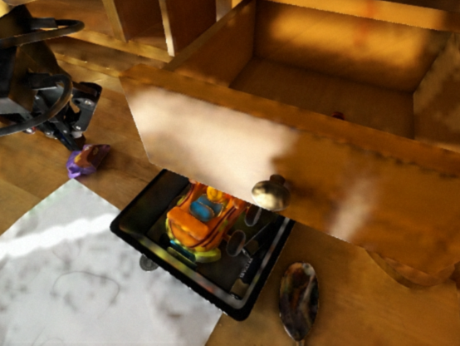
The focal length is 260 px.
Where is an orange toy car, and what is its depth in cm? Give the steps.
Pixel: (211, 209)
Edges: (167, 210), (244, 241)
Span in pixels = √((244 − 167)² + (241 − 210)²) = 83 px
Real span ≈ 9.3 cm
Depth = focal length × real span ÷ span in pixels = 260 × 9.3 ÷ 83 = 29.1 cm
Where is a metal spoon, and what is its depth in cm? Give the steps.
Pixel: (303, 286)
Edges: (279, 303), (318, 303)
Span in pixels = 318 − 279 = 39 px
Real span ≈ 4.1 cm
Depth = focal length × real span ÷ span in pixels = 260 × 4.1 ÷ 39 = 27.3 cm
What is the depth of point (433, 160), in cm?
10.6
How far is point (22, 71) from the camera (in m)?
0.16
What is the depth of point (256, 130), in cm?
12.8
